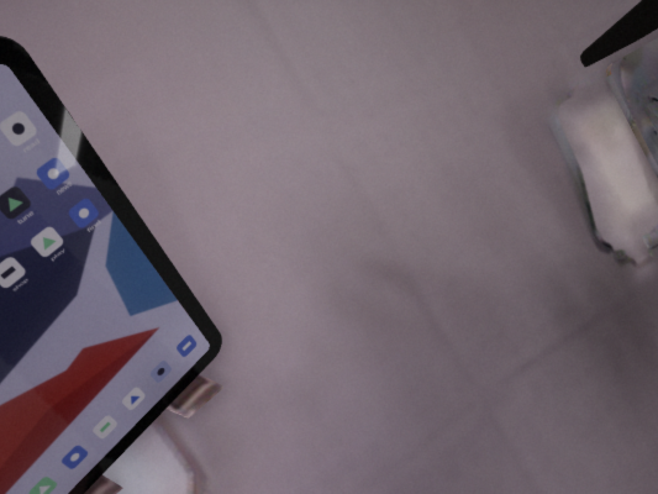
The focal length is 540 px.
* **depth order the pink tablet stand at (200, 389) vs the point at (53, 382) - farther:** pink tablet stand at (200, 389)
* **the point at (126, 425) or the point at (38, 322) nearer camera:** point at (38, 322)
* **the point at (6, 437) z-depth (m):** 0.241
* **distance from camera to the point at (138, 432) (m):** 0.298
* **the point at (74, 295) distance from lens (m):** 0.245
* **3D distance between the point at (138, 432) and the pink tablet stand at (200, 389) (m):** 0.040
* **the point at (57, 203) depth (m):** 0.226
